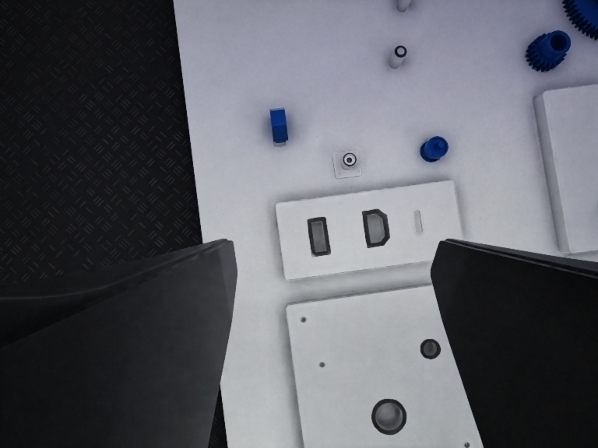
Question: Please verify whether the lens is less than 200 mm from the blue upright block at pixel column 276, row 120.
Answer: No.

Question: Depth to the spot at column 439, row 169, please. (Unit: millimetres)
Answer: The depth is 306 mm.

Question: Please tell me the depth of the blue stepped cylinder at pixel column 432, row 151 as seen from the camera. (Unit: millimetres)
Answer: The depth is 294 mm.

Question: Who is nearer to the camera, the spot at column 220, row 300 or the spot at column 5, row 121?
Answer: That would be the spot at column 220, row 300.

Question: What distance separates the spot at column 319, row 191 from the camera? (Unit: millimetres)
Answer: About 305 mm from the camera.

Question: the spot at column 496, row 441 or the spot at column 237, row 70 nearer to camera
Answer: The closer one is the spot at column 496, row 441.

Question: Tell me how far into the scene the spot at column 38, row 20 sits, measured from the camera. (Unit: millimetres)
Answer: The spot at column 38, row 20 sits about 317 mm away.

